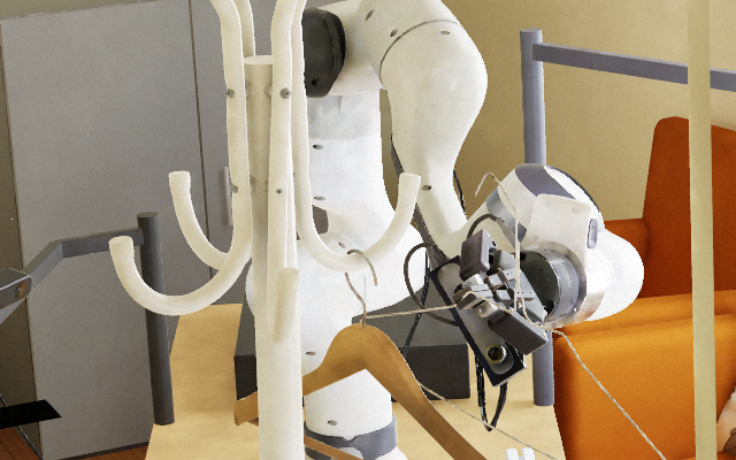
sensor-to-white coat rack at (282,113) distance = 1.8 meters
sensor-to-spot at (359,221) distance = 2.7 meters
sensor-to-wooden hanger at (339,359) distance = 2.0 meters
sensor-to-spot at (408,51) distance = 2.4 meters
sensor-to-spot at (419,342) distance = 3.4 meters
